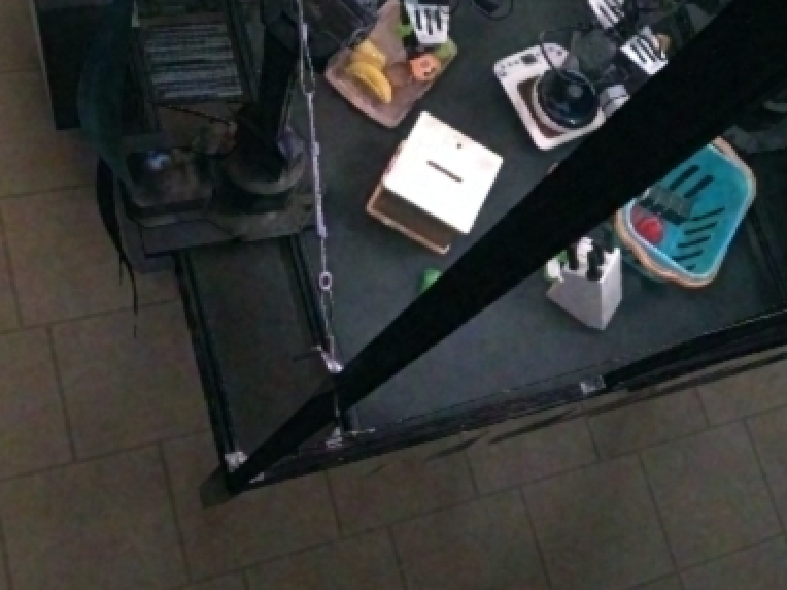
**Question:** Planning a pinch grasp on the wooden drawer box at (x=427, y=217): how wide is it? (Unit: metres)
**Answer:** 0.15

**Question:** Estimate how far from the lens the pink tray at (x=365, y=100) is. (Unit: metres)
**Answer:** 1.48

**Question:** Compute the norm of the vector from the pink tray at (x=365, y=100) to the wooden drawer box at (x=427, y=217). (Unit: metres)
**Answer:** 0.25

